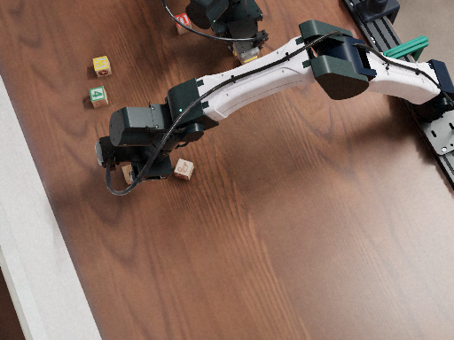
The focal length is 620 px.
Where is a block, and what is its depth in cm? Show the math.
Position in the image: (95, 95)
Edges: (96, 87), (100, 106)
Span in pixels = sqrt((100 - 96)**2 + (106 - 87)**2) = 19 px
Actual span ~ 3.9 cm
Depth = focal length * actual span / span in pixels = 620 * 3.9 / 19 = 127.3 cm
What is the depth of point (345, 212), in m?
1.219
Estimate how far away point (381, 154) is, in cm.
125.6
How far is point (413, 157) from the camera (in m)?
1.252
